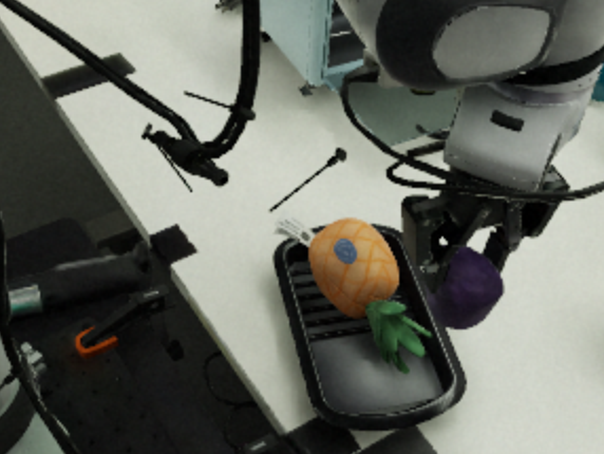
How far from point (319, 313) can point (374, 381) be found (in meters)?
0.10

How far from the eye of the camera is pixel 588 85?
49.8 cm

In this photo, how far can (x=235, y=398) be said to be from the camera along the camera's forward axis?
5.376ft

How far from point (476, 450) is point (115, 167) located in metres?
0.53

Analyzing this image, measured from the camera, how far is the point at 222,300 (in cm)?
84.5

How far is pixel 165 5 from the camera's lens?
4.010 feet

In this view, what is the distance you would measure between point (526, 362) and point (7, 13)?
86.9 centimetres

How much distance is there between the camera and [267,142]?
102.1cm

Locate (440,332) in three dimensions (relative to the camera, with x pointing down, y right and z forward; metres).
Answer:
(0.106, 0.138, 0.789)

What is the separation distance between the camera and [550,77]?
1.576ft

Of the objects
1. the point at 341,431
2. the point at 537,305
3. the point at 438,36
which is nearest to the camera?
the point at 438,36

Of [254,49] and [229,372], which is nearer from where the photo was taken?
[254,49]

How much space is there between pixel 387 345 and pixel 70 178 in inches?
57.21

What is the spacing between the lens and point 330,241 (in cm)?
80.7

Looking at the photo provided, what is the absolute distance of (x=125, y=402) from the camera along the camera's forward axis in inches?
31.23

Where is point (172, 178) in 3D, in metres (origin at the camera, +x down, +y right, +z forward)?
(-0.057, -0.153, 0.968)

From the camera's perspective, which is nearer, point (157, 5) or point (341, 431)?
point (341, 431)
